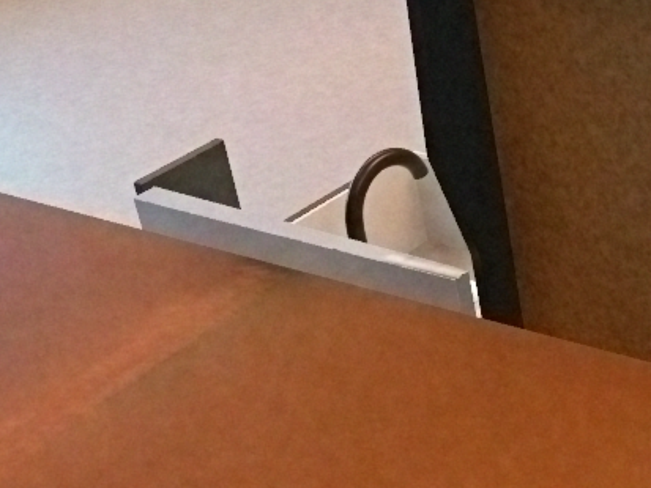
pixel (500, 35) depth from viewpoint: 96.6 cm
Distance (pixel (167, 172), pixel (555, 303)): 38.5 cm
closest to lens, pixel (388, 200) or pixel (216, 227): pixel (216, 227)
